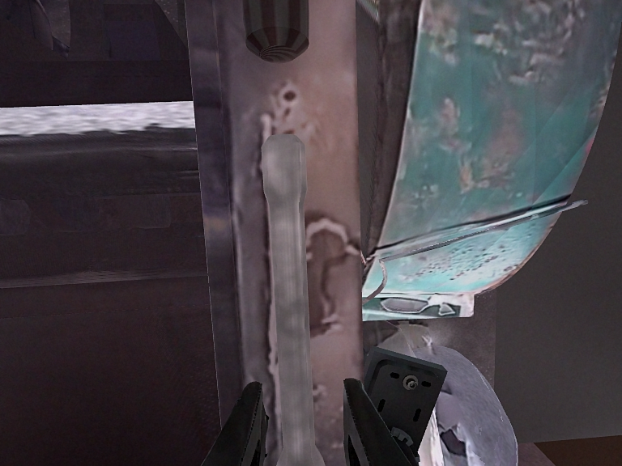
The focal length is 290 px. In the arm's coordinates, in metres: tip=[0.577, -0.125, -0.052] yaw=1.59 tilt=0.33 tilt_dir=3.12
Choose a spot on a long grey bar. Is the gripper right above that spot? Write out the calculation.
Long grey bar: at (295, 371)
Where the gripper would land: (302, 376)
Gap right in the picture ~ -0.002 m
Gap up in the picture ~ 0.002 m
Picture right, in the arm's axes = (cos(yaw), sin(yaw)) = (cos(1.59), sin(1.59)) = (-0.019, 1.000)
Picture up, in the arm's axes = (-sin(yaw), cos(yaw)) = (-1.000, -0.019)
Move = gap right * picture right + gap up * picture up = -0.002 * (-0.019, 1.000) + 0.002 * (-1.000, -0.019) = (-0.002, -0.002) m
Goal = tip + move = (0.577, -0.125) + (-0.002, -0.002) = (0.575, -0.127) m
Distance to move = sqrt((-0.002)**2 + (-0.002)**2) = 0.003 m
Lined up (within 0.02 m)? 0.003 < 0.02, so yes
